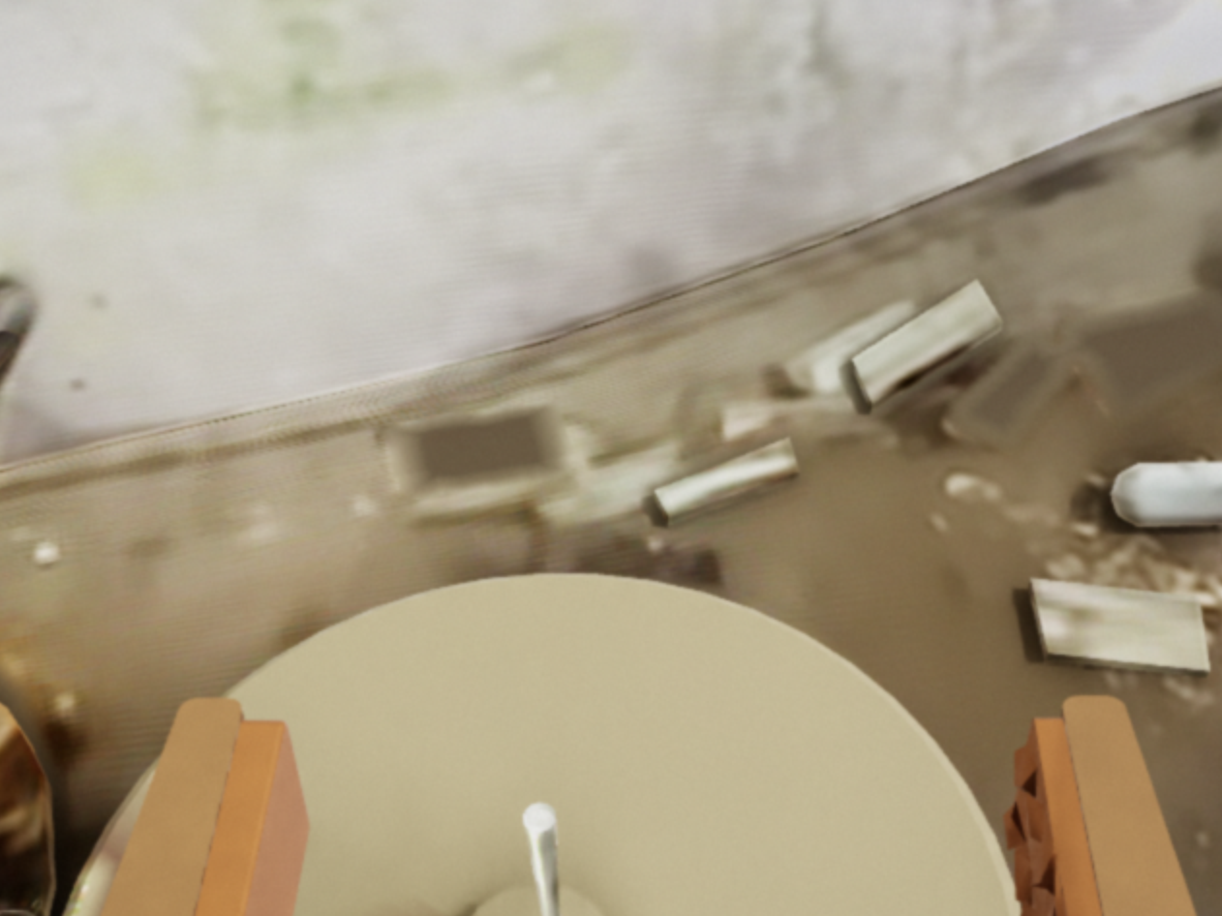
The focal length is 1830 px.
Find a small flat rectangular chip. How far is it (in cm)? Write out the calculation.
Location: (1128, 624)
Opposite edges: (1036, 618), (1204, 637)
Apparent span = √((1204 − 1036)² + (637 − 618)²) = 169 px
True span ≈ 2.6 cm
Depth = focal length × true span / apparent span = 1830 × 2.6 / 169 = 28.2 cm
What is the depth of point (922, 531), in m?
0.301
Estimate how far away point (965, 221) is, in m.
0.330
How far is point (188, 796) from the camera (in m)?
0.120
